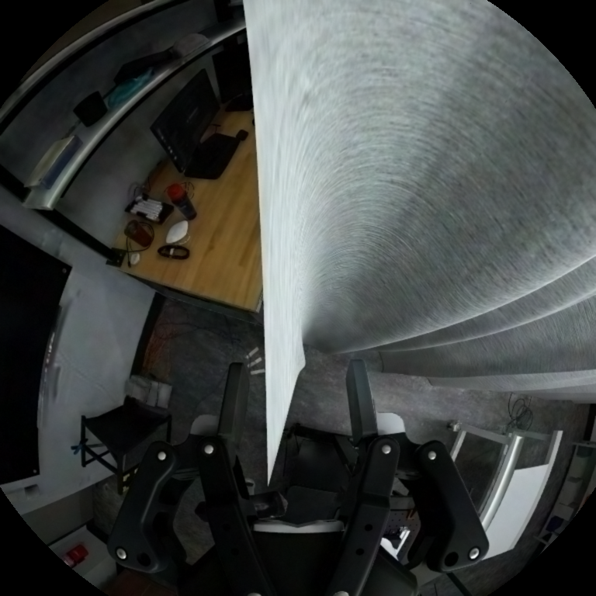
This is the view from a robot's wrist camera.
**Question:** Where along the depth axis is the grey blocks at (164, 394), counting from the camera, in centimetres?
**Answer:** 153.4

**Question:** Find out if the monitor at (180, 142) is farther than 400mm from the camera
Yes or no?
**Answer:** yes

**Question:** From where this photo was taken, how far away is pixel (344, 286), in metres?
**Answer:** 0.387

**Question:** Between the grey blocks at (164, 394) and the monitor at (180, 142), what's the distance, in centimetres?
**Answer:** 165.1

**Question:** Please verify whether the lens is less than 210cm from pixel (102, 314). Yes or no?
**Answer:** yes

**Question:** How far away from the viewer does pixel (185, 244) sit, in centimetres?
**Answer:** 103.4

